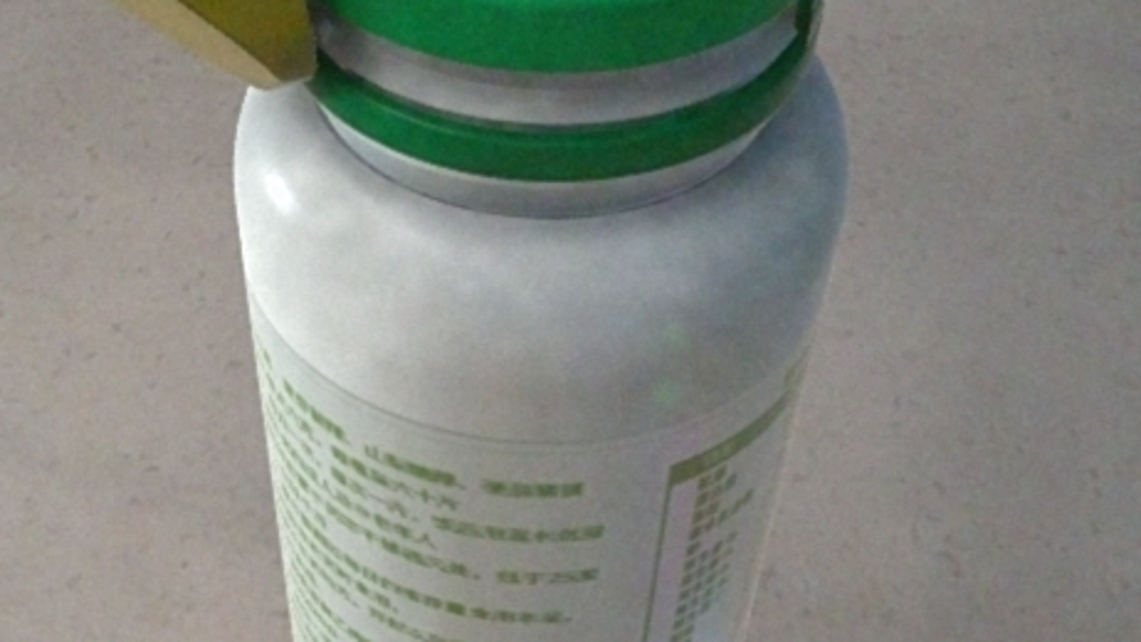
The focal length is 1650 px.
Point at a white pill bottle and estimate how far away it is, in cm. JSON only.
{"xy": [453, 295], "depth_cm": 11.6}
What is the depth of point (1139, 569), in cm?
31.0
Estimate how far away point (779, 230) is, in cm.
12.0
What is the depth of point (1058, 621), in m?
0.303
